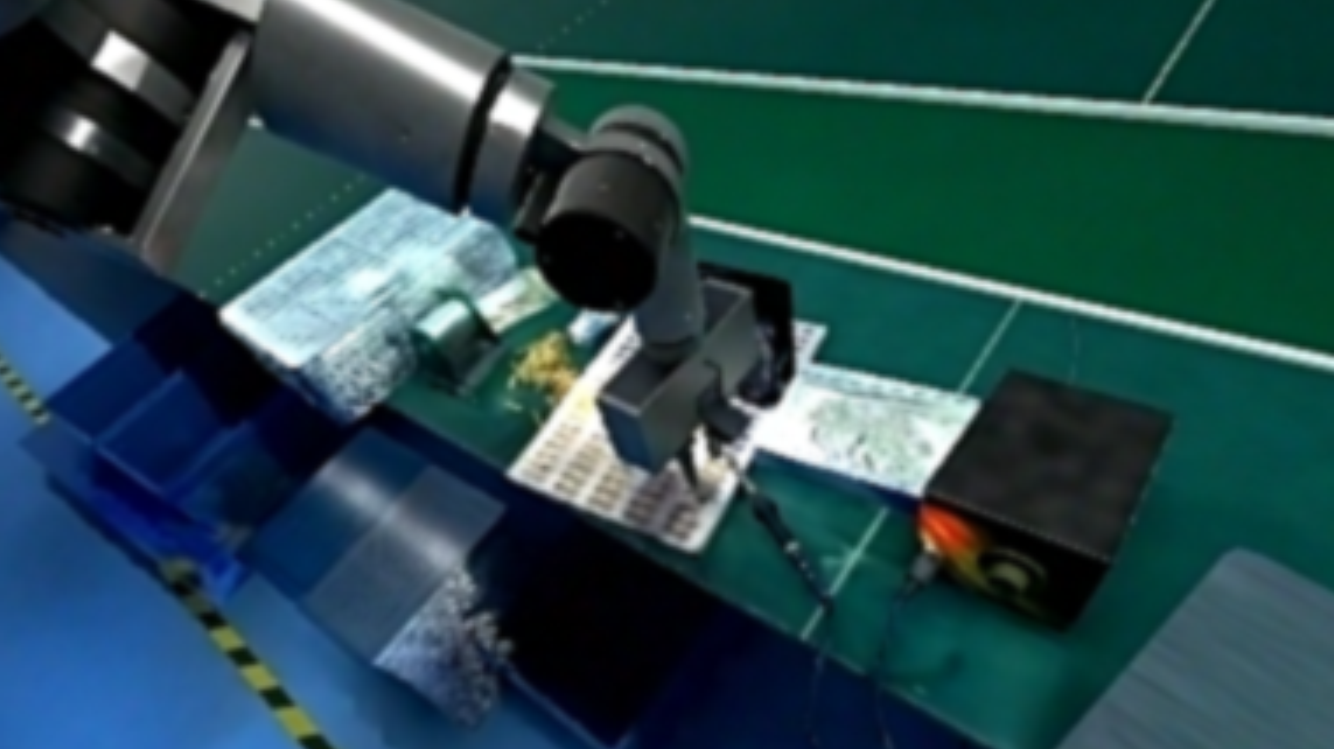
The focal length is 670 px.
how big is the black soldering station at pixel (1052, 449) lengthwise 0.185m
If you stretched a string from the black soldering station at pixel (1052, 449) straight to the white tray at pixel (940, 421), how long would it be? 0.159m
What's the distance from my viewpoint to the black soldering station at pixel (1052, 449)? 0.506m
